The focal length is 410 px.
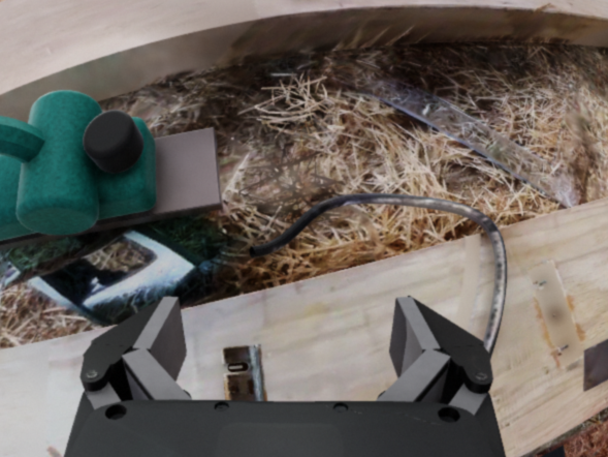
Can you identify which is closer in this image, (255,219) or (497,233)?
(497,233)

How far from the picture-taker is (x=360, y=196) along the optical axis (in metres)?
0.337

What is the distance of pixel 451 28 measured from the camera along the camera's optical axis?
39.7 centimetres

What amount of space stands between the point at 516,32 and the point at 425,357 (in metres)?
0.468

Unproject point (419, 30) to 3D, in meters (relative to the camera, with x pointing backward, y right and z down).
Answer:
(-0.395, 0.126, -0.216)

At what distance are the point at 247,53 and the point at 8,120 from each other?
236mm

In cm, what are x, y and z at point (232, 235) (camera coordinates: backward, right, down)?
(-34.5, -6.1, 0.6)

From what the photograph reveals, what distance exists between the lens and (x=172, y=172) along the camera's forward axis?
35.1 cm

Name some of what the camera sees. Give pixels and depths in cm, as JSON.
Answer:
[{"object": "dark slotted plate", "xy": [251, 389], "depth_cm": 24.4}, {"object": "green electric planer", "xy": [119, 171], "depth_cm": 29.0}, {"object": "black cord", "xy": [425, 202], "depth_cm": 31.2}]

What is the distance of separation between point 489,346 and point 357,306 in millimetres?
93

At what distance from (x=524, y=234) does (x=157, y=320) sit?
276mm

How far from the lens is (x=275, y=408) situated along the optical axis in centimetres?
7.5

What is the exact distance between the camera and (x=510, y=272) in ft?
0.910

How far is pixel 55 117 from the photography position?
0.886 feet

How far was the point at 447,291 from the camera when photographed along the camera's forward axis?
27.1 cm

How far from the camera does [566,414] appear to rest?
0.792 feet

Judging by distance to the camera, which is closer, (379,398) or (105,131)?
(379,398)
